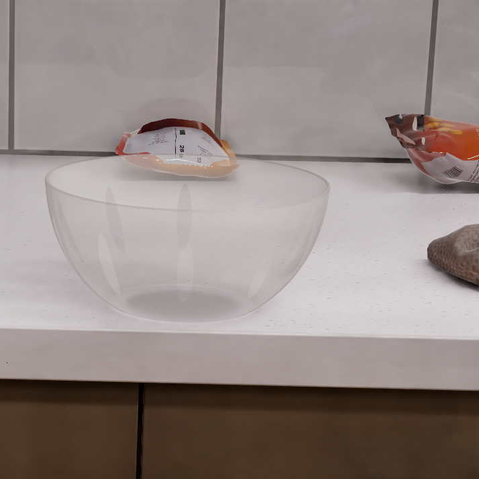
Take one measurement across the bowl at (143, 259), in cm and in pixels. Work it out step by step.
True size ≈ 17.7 cm
Edges: (56, 238), (317, 238)
Apparent size = 317 − 56 = 261 px
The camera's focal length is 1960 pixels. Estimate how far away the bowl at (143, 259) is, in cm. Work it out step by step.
Distance from the camera = focal length × true size / apparent size = 1960 × 17.7 / 261 = 132.9 cm
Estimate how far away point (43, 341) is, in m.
1.335
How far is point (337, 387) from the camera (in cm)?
133.9
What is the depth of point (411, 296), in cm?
142.9
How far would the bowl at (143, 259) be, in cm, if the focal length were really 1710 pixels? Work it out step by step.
Distance from the camera = focal length × true size / apparent size = 1710 × 17.7 / 261 = 116.0 cm
